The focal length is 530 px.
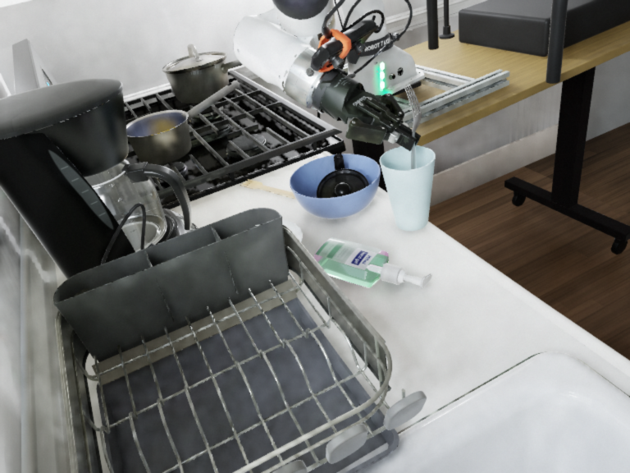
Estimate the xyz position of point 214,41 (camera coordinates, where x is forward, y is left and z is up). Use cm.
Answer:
(182.8, 34.9, 67.7)

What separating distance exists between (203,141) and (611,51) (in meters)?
1.192

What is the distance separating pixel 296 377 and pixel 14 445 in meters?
0.313

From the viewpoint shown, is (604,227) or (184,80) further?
(604,227)

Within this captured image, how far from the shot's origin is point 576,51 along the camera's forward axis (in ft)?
5.149

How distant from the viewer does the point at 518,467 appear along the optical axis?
24.61 inches

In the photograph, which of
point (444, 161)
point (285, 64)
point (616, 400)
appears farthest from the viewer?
point (444, 161)

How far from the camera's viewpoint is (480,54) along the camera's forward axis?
1.693m

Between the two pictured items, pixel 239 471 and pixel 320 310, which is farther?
pixel 320 310

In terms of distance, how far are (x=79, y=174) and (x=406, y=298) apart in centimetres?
50.7

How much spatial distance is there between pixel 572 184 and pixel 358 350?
5.996 feet

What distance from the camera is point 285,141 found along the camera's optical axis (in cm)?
122.2

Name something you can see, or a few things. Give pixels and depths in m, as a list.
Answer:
- steel fork (416, 115): 0.796 m
- pump bottle (347, 254): 0.804 m
- blue bowl (312, 176): 1.050 m
- steel pot lid (186, 67): 1.487 m
- grey dish rack (79, 426): 0.544 m
- cutlery caddy (139, 286): 0.666 m

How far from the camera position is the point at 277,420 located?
0.611 m

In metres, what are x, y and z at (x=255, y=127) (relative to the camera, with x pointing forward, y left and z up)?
(1.343, 0.152, 0.277)

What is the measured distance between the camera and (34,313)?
785 millimetres

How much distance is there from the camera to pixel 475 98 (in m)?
1.393

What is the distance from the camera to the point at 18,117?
0.722 metres
